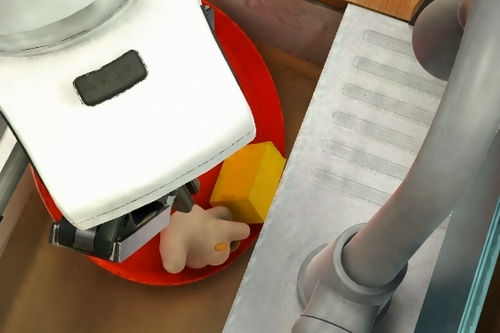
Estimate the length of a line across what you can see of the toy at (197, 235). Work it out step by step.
True span ≈ 5.6 cm
Endpoints: (160, 243), (249, 226)
Apparent span = √((249 − 160)² + (243 − 226)²) = 91 px
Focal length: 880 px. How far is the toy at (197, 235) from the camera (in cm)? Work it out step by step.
Distance = focal length × true span / apparent span = 880 × 5.6 / 91 = 54.2 cm
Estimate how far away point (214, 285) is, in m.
0.574
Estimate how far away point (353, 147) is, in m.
0.496
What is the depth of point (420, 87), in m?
0.507
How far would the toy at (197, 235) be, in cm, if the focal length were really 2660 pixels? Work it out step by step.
Distance = focal length × true span / apparent span = 2660 × 5.6 / 91 = 163.7 cm
